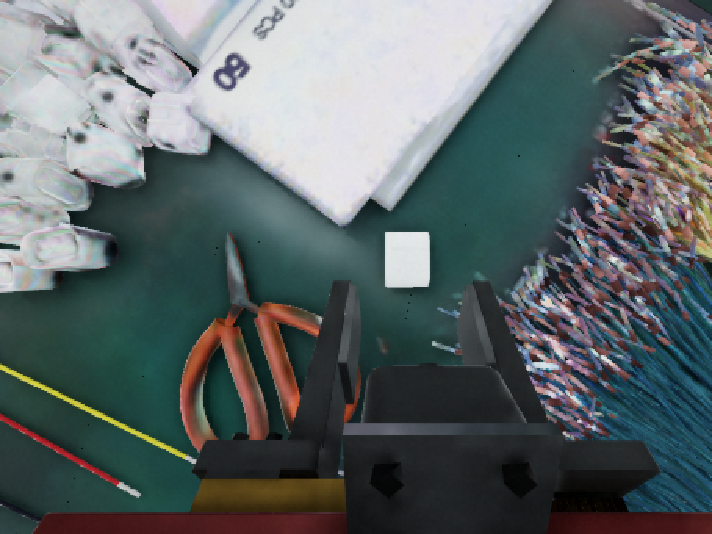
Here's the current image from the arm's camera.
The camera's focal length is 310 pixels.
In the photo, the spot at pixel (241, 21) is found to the left of the gripper.
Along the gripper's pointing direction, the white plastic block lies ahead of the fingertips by 38 millimeters.
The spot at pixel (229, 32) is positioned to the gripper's left.
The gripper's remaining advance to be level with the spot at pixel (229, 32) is 122 millimeters.
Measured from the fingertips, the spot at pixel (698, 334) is 147 millimeters away.
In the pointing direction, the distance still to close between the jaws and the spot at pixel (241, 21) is 126 millimeters.
